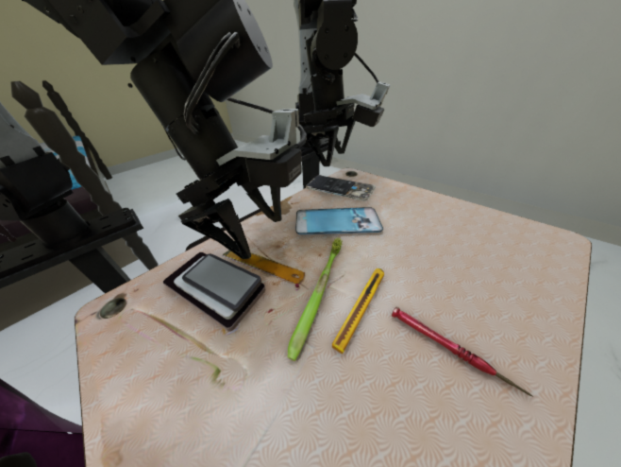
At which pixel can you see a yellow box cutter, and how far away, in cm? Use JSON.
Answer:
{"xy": [351, 327], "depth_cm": 24.2}

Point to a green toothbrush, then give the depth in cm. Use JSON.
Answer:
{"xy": [294, 350], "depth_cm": 22.1}

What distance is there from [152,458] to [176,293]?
0.542 ft

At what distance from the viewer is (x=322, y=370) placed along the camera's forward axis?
0.216 m

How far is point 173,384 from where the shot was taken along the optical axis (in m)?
0.202

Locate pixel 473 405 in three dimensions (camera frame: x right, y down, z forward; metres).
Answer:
(0.141, 0.150, 0.199)

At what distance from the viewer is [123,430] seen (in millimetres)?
174

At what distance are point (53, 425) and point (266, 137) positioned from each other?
0.516m

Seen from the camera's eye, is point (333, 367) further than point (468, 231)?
No

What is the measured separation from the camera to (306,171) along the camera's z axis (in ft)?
2.370

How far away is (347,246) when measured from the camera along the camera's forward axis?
35.5 cm

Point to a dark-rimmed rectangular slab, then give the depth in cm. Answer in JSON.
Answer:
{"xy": [169, 281], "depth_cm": 28.9}

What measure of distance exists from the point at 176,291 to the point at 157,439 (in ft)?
0.500

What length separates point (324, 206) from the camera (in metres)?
0.449

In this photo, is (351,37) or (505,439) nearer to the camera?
(505,439)

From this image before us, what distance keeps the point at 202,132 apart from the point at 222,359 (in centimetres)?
23.7

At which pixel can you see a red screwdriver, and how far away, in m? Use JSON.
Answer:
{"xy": [445, 342], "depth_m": 0.230}

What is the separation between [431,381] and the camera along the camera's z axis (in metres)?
0.212

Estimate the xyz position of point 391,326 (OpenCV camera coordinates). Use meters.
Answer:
(0.090, 0.107, 0.252)

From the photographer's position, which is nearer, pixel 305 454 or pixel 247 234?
pixel 305 454

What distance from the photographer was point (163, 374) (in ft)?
0.683

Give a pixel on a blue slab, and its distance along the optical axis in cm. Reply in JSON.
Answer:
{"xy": [322, 216], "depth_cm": 41.8}
